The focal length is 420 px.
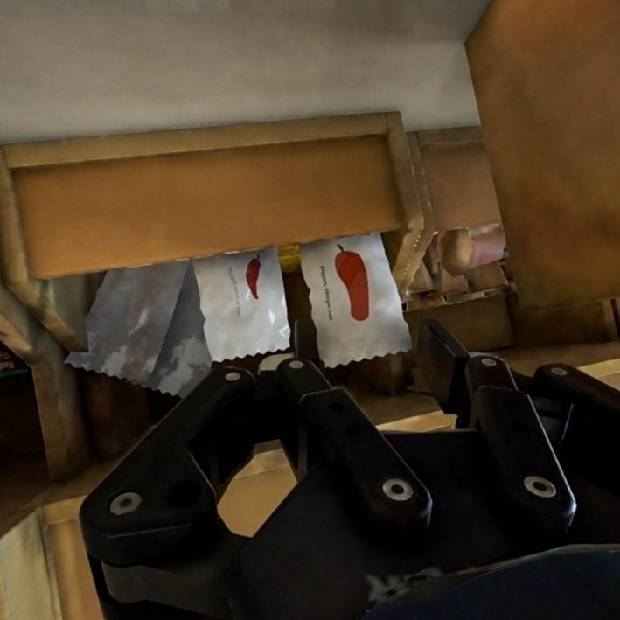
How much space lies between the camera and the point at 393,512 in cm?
6.8

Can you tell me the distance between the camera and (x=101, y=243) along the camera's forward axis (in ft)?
0.531

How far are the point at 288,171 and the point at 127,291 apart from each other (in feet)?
0.342

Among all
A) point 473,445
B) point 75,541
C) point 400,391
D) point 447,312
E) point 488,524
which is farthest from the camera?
point 447,312

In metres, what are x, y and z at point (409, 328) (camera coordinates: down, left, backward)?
(0.017, -0.087, -0.366)

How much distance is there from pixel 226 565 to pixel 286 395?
4.8 centimetres

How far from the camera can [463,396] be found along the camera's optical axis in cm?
13.2

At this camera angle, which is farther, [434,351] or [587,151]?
[434,351]

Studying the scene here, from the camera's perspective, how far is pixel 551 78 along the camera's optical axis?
0.371 feet

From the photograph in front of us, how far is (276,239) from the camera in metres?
0.174

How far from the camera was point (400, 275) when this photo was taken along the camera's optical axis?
21.3 cm

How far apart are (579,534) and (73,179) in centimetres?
18.7

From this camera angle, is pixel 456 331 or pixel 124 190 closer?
pixel 124 190

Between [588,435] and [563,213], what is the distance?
6.3 cm

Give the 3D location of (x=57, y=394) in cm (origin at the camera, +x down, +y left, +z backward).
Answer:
(3.7, 10.9, -18.0)

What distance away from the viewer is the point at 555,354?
0.912ft

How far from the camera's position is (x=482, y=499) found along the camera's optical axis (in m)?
0.079
